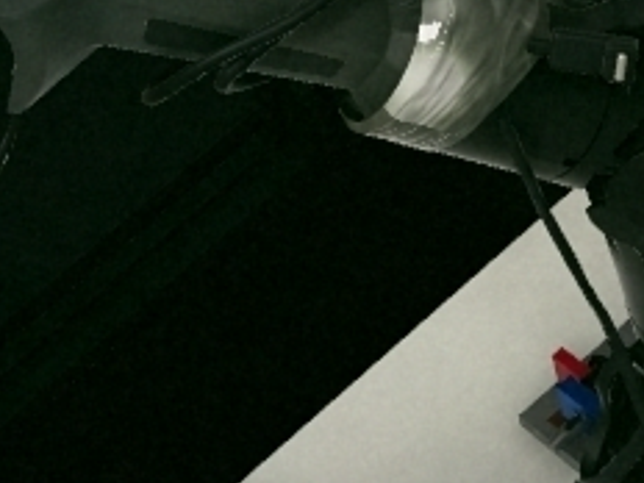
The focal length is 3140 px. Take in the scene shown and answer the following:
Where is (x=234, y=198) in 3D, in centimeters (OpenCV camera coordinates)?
(-3.8, -1.9, 136.8)

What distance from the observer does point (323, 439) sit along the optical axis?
128.9 cm

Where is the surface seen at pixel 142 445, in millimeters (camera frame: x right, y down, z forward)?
(-96, 109, 1700)

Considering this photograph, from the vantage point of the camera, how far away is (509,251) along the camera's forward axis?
132.9 cm

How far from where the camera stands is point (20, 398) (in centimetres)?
131.9

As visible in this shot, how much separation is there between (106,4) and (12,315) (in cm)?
47.2

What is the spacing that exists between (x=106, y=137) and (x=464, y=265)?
1.619ft

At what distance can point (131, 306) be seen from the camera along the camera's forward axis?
4.387 feet

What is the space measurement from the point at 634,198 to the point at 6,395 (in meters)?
0.431

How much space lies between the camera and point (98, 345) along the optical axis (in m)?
1.330

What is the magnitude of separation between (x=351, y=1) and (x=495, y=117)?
5.6 centimetres

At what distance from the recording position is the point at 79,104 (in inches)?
55.04

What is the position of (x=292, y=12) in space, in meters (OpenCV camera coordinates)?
(-0.008, -0.065, 0.894)

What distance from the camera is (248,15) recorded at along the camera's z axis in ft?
2.951

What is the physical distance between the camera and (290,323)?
1.738 metres

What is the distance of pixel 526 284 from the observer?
4.323 ft
